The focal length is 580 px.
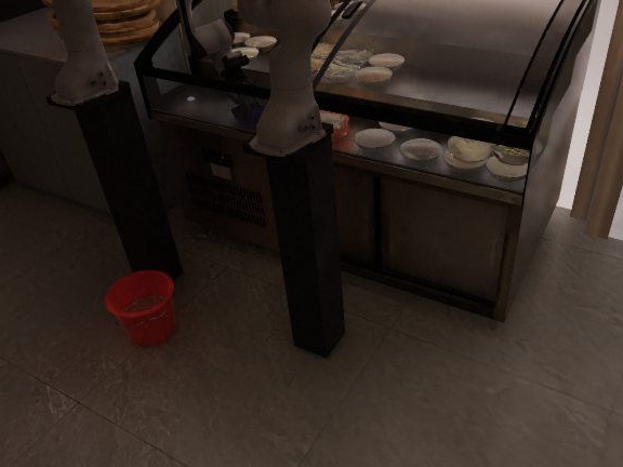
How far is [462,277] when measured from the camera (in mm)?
2065

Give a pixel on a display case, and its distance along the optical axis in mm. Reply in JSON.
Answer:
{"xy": [538, 182], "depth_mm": 1851}

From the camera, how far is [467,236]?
194.9 centimetres

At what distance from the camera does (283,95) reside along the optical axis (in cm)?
152.6

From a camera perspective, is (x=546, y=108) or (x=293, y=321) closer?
(x=546, y=108)

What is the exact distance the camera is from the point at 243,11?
4.733 ft

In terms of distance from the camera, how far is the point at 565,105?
1.93 m

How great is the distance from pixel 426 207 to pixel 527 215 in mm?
335

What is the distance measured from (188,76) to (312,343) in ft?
3.46

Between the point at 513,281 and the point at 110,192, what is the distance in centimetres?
150.1

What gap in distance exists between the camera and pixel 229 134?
215.8 cm

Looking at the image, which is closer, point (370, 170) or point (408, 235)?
point (370, 170)

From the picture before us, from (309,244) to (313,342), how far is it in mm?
457

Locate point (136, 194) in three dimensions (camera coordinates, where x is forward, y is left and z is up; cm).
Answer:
(219.3, 64.7, 14.7)

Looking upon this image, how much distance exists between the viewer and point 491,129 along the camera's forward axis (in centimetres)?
160.2

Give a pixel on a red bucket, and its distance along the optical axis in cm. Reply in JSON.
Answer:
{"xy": [148, 292], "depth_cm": 230.1}

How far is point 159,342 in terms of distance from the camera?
7.274 ft

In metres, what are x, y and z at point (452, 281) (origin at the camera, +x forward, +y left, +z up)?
(2.102, -0.520, -0.178)

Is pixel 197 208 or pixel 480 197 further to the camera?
pixel 197 208
